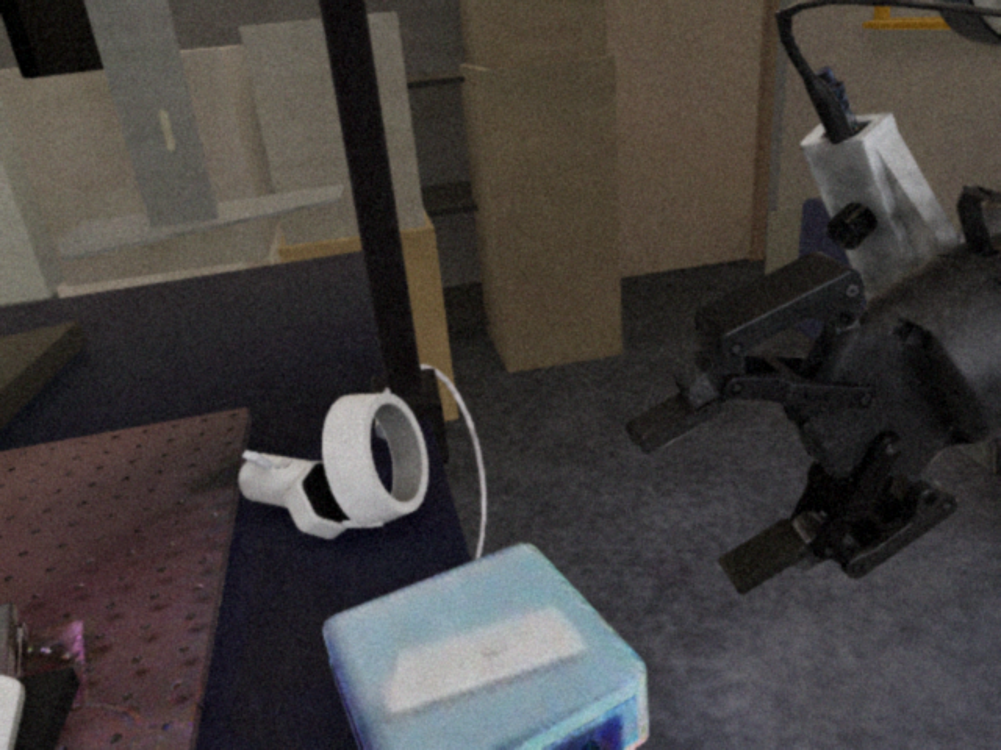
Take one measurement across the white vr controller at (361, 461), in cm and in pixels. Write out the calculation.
Actual size ≈ 11.1 cm
Opposite edges: (277, 504), (422, 432)
Apparent size = √((422 - 277)² + (504 - 432)²) = 162 px
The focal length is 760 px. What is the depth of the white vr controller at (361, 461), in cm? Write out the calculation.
Depth = focal length × actual size / apparent size = 760 × 11.1 / 162 = 52.1 cm
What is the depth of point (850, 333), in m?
0.298
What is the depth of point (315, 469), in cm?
50.7
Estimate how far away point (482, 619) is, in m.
0.367
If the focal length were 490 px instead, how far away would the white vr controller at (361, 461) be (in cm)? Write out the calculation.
Depth = focal length × actual size / apparent size = 490 × 11.1 / 162 = 33.6 cm
